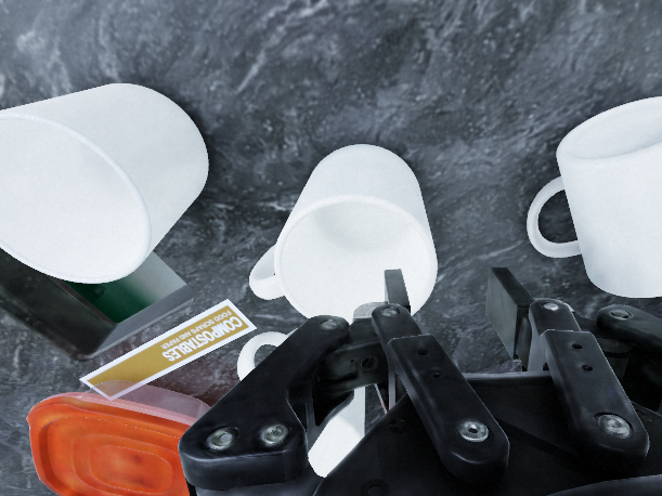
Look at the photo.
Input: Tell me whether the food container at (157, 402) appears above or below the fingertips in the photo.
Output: In the photo, the food container at (157, 402) is below the fingertips.
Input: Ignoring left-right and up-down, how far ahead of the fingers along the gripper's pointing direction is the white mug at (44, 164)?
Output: 7.2 centimeters in the pointing direction.
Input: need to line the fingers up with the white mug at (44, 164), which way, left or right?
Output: For the white mug at (44, 164), it's left.
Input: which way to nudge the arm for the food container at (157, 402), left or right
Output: I'm going with left.
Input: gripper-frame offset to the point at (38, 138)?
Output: Move 19.5 centimeters to the left, 5.5 centimeters up and 6.8 centimeters forward.
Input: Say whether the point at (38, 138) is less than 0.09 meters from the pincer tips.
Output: no
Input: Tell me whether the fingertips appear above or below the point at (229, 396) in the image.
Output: In the image, the fingertips are above the point at (229, 396).
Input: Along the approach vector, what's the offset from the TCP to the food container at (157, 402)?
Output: Still 13.6 centimeters.
